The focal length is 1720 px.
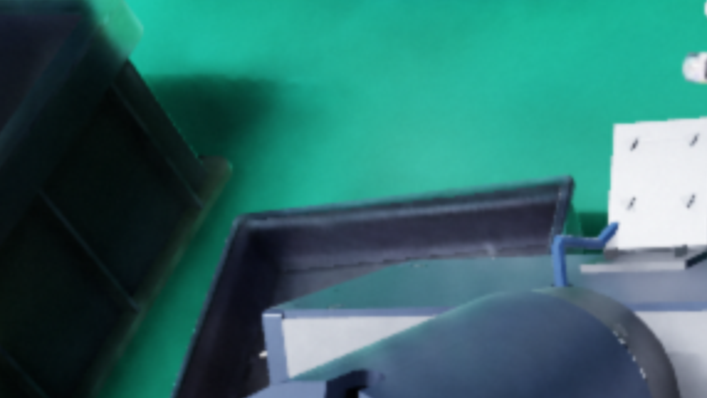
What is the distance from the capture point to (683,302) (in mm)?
362

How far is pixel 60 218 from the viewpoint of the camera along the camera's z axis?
32.74 inches

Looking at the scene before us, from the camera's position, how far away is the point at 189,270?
900 millimetres

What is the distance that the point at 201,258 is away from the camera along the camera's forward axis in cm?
90.3

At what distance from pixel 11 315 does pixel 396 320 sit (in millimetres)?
460

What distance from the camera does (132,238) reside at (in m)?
0.888

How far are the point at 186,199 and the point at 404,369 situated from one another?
626mm

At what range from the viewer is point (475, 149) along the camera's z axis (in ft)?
2.844

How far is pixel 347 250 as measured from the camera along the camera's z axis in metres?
0.837

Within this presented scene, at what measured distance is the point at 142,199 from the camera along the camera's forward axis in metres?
0.892

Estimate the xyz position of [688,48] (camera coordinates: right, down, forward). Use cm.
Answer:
(16.6, -7.5, 84.9)

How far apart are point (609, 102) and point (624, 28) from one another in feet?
0.173

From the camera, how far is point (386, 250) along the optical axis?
32.62 inches

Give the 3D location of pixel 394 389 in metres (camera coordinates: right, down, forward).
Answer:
(0.007, 0.032, 0.286)

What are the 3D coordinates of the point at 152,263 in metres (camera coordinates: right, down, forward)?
(-0.105, 0.034, 0.901)
